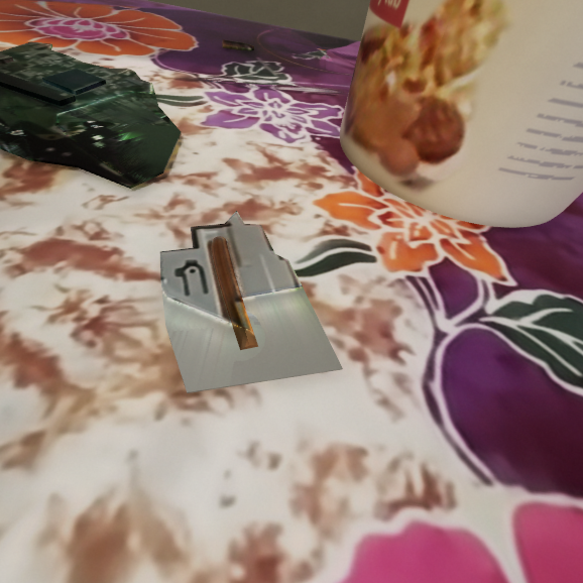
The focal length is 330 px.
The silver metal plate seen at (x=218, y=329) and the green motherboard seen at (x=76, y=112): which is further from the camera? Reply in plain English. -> the green motherboard
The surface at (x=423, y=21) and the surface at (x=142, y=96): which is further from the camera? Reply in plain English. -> the surface at (x=142, y=96)
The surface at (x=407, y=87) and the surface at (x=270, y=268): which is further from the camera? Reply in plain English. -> the surface at (x=407, y=87)
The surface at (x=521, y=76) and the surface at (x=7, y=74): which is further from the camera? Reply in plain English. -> the surface at (x=7, y=74)
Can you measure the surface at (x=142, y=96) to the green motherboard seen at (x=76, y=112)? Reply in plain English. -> roughly 4.8 centimeters
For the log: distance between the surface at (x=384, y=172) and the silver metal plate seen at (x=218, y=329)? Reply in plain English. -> Best guess: 14.1 centimeters.
